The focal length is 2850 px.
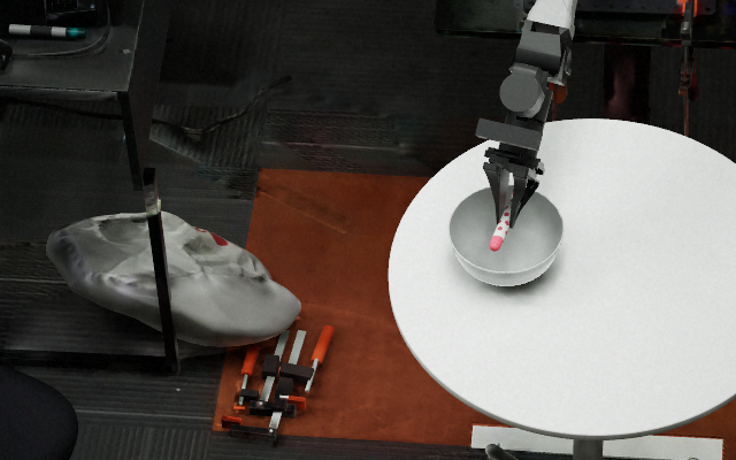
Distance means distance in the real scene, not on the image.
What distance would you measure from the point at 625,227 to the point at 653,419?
1.174 ft

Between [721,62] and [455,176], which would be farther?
[721,62]

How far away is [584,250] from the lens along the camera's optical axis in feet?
13.891

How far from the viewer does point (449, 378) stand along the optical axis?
4.090 m

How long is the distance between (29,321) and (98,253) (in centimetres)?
26.9

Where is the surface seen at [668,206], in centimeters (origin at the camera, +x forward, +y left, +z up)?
(428.2, -45.2, 3.5)

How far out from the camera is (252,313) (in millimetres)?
4979

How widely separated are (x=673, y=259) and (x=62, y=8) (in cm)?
107.2

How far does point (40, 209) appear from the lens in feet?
17.419

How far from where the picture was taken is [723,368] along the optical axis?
13.385 feet

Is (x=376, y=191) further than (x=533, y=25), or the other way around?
(x=376, y=191)

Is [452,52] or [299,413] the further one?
[452,52]

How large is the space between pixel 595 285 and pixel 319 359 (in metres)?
0.944

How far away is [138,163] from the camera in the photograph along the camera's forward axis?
4.599 meters

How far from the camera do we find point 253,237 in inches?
206.26

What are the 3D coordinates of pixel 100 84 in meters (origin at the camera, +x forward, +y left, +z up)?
(4.481, 0.421, 0.229)

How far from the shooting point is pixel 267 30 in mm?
5579
